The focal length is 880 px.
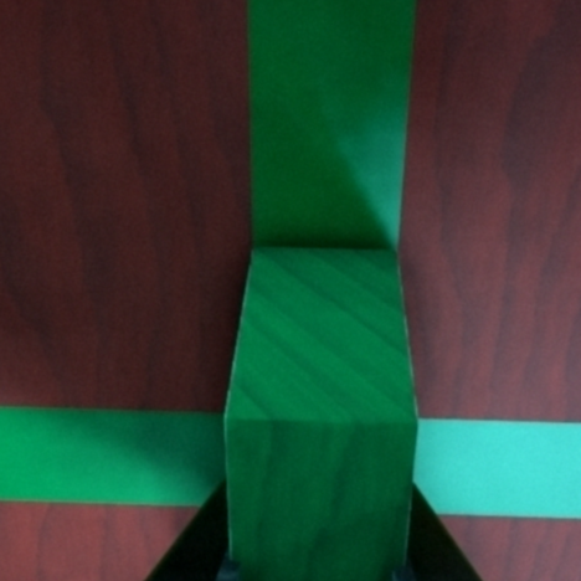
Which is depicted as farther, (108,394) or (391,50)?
(108,394)

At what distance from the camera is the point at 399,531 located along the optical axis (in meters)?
0.07

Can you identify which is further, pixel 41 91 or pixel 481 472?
pixel 481 472

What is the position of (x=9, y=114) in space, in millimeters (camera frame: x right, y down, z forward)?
(-25, -16, 80)

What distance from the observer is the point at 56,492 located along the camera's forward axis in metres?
0.10

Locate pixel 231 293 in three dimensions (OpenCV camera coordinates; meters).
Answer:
(-0.006, 0.000, 0.089)

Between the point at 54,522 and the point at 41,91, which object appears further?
the point at 54,522

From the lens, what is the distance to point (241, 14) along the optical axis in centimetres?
7.4

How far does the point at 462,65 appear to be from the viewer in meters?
0.08

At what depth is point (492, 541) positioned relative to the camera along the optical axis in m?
0.10

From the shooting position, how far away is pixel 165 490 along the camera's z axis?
0.10 meters

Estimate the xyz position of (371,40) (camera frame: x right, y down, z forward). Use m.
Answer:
(0.007, -0.021, 0.075)

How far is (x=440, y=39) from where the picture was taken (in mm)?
75

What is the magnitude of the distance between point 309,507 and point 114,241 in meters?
0.03

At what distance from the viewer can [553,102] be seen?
77 mm

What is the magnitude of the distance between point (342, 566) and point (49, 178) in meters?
0.04

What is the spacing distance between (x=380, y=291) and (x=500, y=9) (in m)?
0.03

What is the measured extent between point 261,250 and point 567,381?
3.6 centimetres

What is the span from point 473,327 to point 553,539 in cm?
3.2

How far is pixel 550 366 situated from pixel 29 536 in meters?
0.07

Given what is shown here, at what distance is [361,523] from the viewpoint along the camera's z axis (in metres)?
0.07
